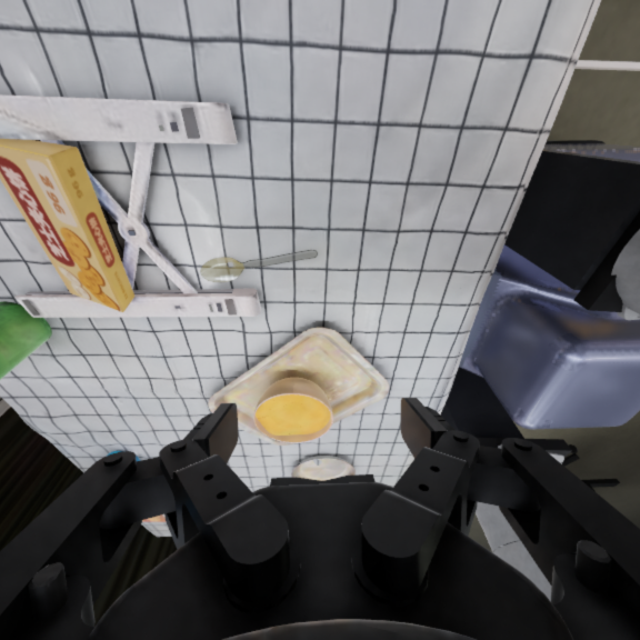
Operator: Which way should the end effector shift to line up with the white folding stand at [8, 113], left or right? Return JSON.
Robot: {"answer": "left"}
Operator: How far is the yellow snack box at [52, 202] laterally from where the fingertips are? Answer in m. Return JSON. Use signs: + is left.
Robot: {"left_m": 0.228}
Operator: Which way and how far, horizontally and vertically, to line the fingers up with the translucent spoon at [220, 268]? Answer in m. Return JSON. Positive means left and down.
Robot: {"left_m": 0.111, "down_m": -0.091}
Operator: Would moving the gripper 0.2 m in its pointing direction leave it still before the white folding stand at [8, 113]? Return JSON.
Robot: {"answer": false}
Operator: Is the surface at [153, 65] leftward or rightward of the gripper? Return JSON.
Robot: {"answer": "left"}
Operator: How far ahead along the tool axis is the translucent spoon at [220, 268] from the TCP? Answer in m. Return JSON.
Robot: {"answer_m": 0.180}
